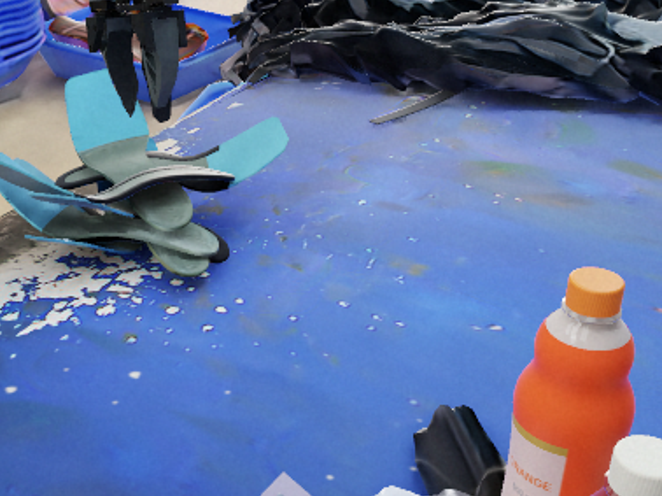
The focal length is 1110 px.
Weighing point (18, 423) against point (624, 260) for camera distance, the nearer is point (18, 423).
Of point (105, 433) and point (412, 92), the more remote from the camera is point (412, 92).
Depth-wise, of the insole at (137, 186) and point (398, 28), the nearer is the insole at (137, 186).
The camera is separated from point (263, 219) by 1144 millimetres.
